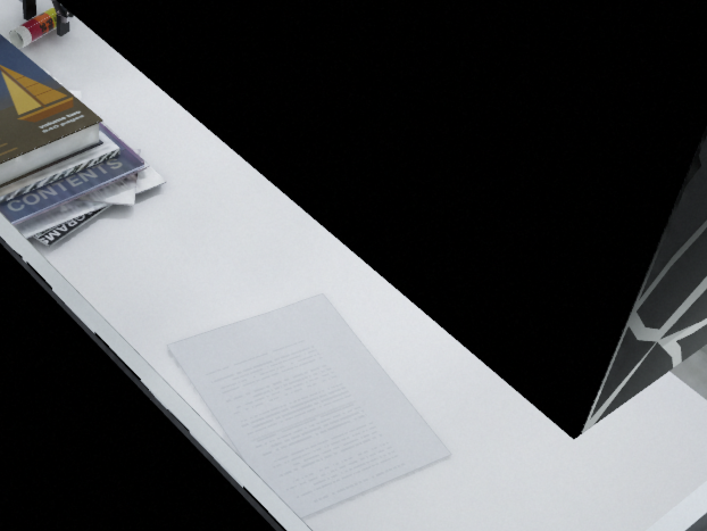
- How long would a straight line from the paper at (340,432) to the blue magazine at (72,190) be? Use a full sentence.
- The vector from the paper at (340,432) to the blue magazine at (72,190) has a length of 0.48 m.
- Not the pixel distance, the real one: how far is the spot at pixel (2,471) from the thin book at (26,185)? Reply in plain English.
- Straight-line distance, the spot at pixel (2,471) to the thin book at (26,185): 0.40 m.
- Could you work out the distance between the spot at pixel (401,308) and the spot at pixel (296,397)? Use a full sentence.
- The actual distance between the spot at pixel (401,308) and the spot at pixel (296,397) is close to 0.21 m.
